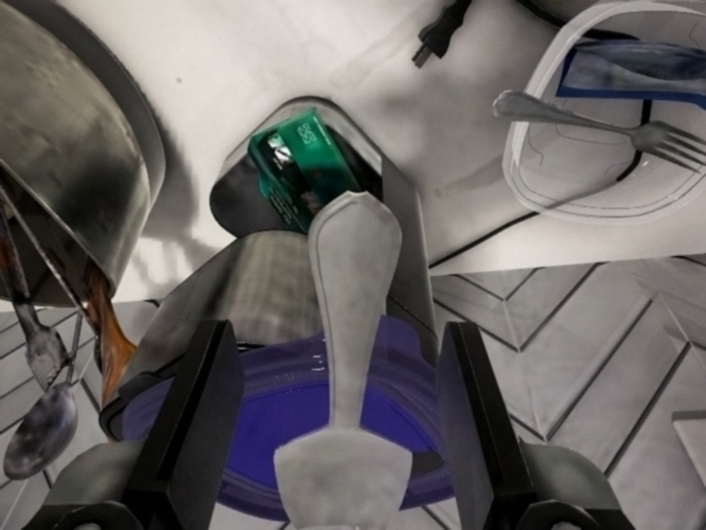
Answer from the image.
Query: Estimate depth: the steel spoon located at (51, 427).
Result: About 34.9 cm from the camera.
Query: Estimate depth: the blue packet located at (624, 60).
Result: About 31.8 cm from the camera.
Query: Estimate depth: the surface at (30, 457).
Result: About 33.3 cm from the camera.
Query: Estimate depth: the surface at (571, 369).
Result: About 40.2 cm from the camera.
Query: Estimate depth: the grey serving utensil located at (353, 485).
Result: About 25.8 cm from the camera.
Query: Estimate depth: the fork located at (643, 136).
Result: About 35.0 cm from the camera.
